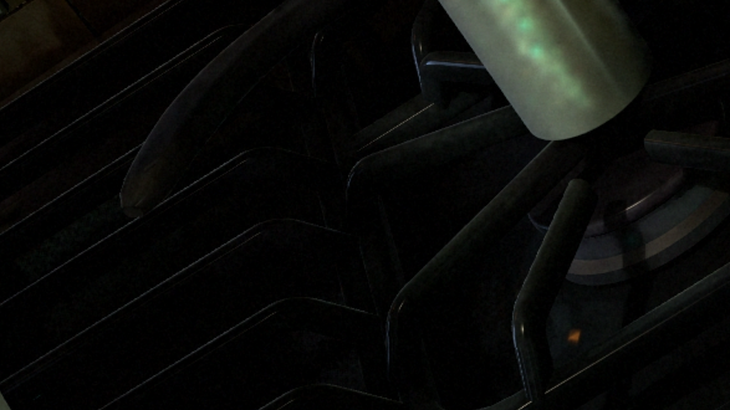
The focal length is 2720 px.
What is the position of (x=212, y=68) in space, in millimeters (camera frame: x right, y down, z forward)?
(-60, -54, 1073)

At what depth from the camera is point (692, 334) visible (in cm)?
92.5

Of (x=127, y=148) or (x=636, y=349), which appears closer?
(x=636, y=349)

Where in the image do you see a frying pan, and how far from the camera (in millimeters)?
(226, 85), 1058 millimeters

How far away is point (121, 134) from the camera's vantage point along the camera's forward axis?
1.389m

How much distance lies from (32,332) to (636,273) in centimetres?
37.9

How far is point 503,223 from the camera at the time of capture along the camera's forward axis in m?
0.990

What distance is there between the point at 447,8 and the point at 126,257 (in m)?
0.226

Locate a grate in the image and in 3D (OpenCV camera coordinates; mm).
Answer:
(322, 174), at (-18, -13, 1126)

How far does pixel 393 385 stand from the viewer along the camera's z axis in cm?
98.5

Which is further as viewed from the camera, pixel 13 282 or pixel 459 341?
pixel 13 282

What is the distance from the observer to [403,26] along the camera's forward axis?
1.297 m

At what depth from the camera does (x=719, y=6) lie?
1.143 meters

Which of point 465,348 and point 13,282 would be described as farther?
point 13,282

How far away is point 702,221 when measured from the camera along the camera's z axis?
996 millimetres

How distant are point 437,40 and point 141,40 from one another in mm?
203

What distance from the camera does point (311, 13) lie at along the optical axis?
109.5cm

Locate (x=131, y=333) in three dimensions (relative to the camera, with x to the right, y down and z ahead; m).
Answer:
(-0.093, 0.051, 1.081)

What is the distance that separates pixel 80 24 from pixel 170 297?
395 millimetres
